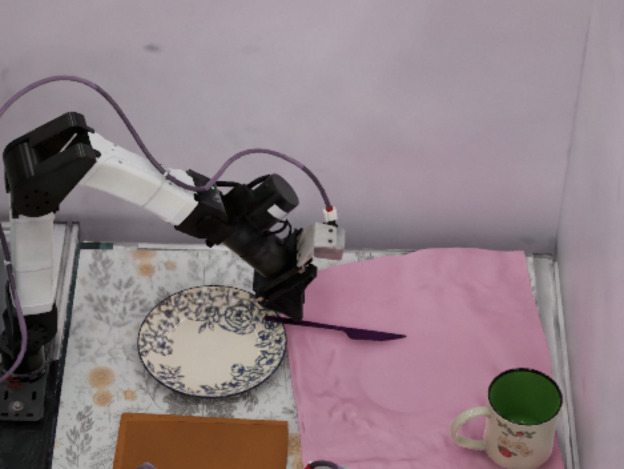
Report the depth value at pixel (x=439, y=443). Use m.
=> Looks like 2.66 m.
how far the dark purple knife near (x=378, y=337) from the cream mug near (x=528, y=432)
Use m.
=> Just about 0.33 m.
If I'm looking through this camera, how far away is the cream plate near (x=236, y=359), in m?
=> It's 2.76 m away.
Work out how far the cream mug near (x=528, y=432) is from the camera's viewpoint. Use m.
=> It's roughly 2.56 m from the lens.
Depth reading at pixel (x=148, y=332), in m?
=> Roughly 2.78 m from the viewpoint.
I'm wondering how far pixel (x=527, y=363) is from the cream plate near (x=236, y=359). Use m.
=> roughly 0.43 m
what is distance of pixel (x=527, y=363) to the camera
Use m.
=> That's 2.77 m.
Please tell me the depth of the dark purple knife near (x=378, y=337) as seen from the camera. Use m.
=> The dark purple knife near (x=378, y=337) sits about 2.79 m away.
